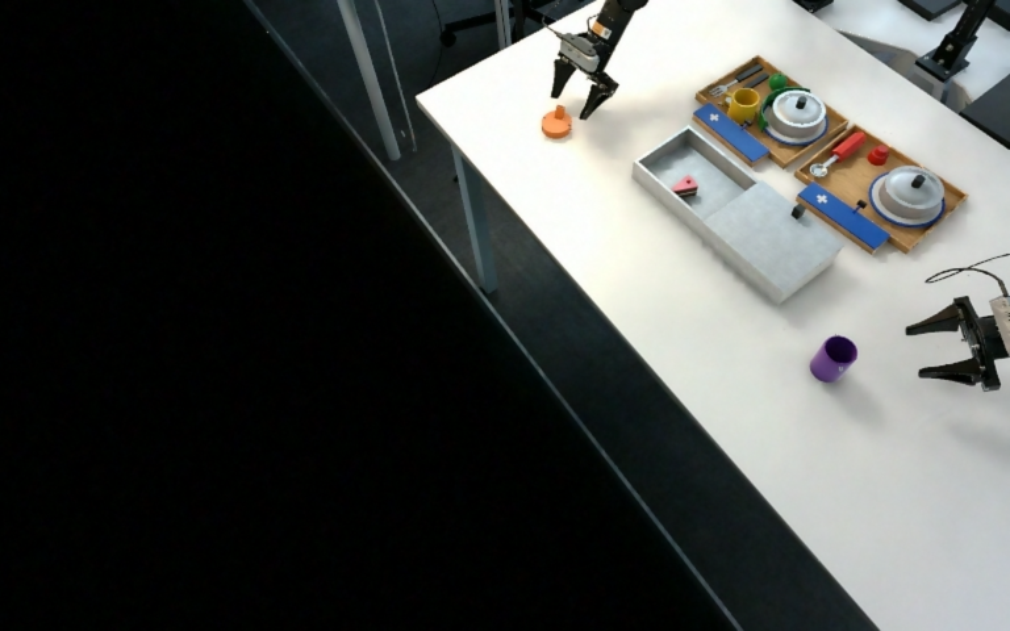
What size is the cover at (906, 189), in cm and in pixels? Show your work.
True size ≈ 9.4 cm
Endpoints: (886, 176), (934, 208)
Apparent size = √((934 − 886)² + (208 − 176)²) = 58 px
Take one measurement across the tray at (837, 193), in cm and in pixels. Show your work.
True size ≈ 23.9 cm
Endpoints: (812, 157), (930, 231)
Apparent size = √((930 − 812)² + (231 − 157)²) = 139 px
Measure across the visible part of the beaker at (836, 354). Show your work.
True size ≈ 7.6 cm
Endpoints: (816, 378), (849, 340)
Apparent size = √((849 − 816)² + (378 − 340)²) = 50 px
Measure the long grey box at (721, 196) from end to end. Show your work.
True size ≈ 37.2 cm
Endpoints: (661, 142), (813, 277)
Apparent size = √((813 − 661)² + (277 − 142)²) = 203 px
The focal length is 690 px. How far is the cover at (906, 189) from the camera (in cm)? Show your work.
Depth = focal length × true size ÷ apparent size = 690 × 9.4 ÷ 58 = 111.8 cm
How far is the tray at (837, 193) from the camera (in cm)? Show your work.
Depth = focal length × true size ÷ apparent size = 690 × 23.9 ÷ 139 = 118.6 cm
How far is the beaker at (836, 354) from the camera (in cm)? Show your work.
Depth = focal length × true size ÷ apparent size = 690 × 7.6 ÷ 50 = 104.9 cm
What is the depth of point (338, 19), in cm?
274.4
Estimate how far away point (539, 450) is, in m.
1.826
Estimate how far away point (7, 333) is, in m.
1.055
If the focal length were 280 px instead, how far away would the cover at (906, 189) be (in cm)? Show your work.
Depth = focal length × true size ÷ apparent size = 280 × 9.4 ÷ 58 = 45.4 cm
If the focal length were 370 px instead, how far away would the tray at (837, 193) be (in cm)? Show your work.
Depth = focal length × true size ÷ apparent size = 370 × 23.9 ÷ 139 = 63.6 cm
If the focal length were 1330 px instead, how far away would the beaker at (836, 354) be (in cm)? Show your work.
Depth = focal length × true size ÷ apparent size = 1330 × 7.6 ÷ 50 = 202.2 cm
